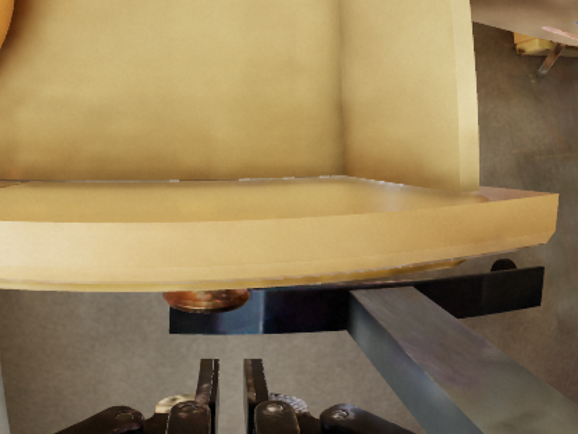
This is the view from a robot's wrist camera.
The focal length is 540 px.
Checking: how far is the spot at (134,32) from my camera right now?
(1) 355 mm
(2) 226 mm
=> 2
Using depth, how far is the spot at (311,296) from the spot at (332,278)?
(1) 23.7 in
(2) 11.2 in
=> 1
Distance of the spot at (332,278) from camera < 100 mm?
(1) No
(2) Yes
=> 1
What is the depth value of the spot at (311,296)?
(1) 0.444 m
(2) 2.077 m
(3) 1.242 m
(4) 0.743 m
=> 4
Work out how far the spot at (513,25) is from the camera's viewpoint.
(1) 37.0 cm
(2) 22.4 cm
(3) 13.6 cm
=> 1
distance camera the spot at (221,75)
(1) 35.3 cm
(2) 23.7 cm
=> 2
